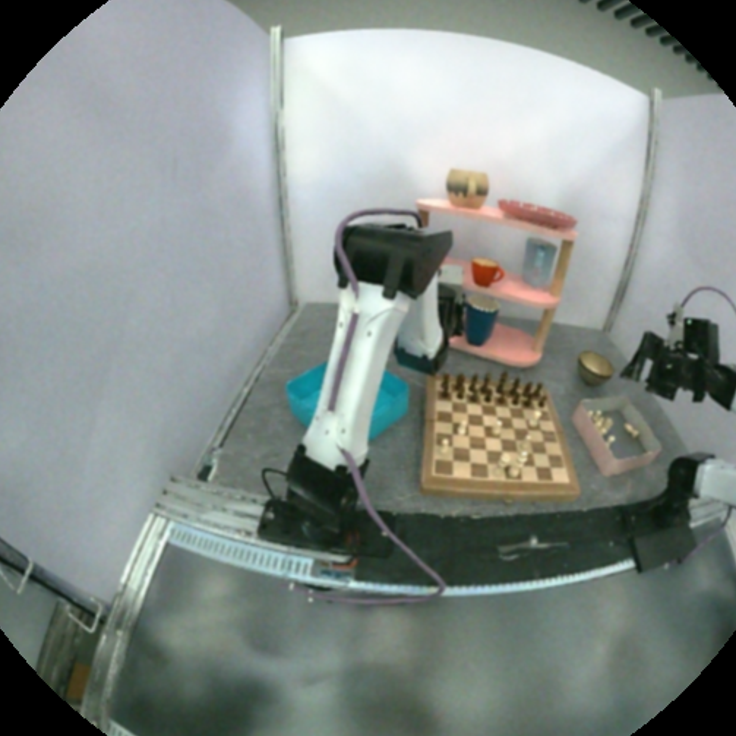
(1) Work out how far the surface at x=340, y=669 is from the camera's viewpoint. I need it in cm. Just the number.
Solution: 25.1
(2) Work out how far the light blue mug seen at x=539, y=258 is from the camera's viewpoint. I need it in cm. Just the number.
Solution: 60.1
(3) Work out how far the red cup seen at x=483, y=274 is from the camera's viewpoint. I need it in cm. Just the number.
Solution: 63.0
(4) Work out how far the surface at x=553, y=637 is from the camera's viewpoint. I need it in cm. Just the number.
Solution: 25.4
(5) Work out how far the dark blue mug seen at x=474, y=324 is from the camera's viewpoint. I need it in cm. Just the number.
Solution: 71.8
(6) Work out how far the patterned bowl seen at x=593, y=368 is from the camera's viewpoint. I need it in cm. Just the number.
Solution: 70.9
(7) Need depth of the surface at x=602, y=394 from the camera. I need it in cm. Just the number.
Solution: 65.2
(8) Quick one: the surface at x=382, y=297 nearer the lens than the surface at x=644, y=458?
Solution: Yes
